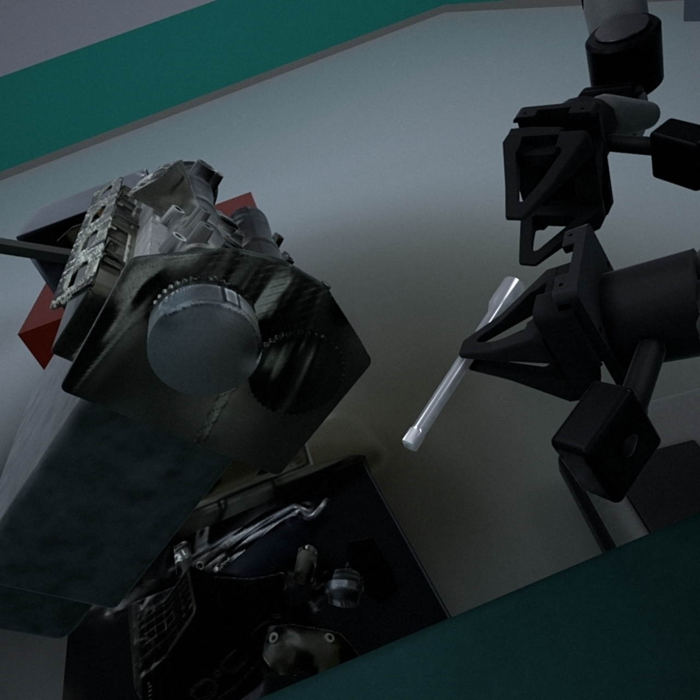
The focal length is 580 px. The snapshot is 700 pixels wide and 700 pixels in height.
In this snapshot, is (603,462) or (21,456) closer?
(603,462)

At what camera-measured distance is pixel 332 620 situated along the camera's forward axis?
1.016 meters

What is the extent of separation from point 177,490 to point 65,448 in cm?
11.5

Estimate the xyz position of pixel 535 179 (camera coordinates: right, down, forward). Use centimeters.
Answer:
(15.6, -14.3, 48.5)

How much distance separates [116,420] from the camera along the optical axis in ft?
1.722

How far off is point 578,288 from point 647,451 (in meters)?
0.086

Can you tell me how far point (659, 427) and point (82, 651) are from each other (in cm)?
115.7

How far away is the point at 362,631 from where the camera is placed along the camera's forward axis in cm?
98.4

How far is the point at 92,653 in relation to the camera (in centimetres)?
110.4

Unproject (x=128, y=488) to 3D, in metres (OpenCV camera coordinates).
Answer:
(-0.218, 0.135, 0.567)

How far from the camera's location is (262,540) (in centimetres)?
120.7

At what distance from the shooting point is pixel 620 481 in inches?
10.63

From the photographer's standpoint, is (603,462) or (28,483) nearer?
(603,462)

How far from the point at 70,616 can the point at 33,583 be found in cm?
9.3

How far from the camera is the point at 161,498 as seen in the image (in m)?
0.584

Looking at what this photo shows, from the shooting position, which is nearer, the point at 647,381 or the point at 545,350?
the point at 647,381

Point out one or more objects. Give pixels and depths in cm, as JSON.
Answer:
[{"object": "black boxy engine component", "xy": [200, 641], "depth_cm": 98.5}, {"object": "long silver extension bar", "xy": [415, 436], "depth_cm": 36.4}]

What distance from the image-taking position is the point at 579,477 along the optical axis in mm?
279
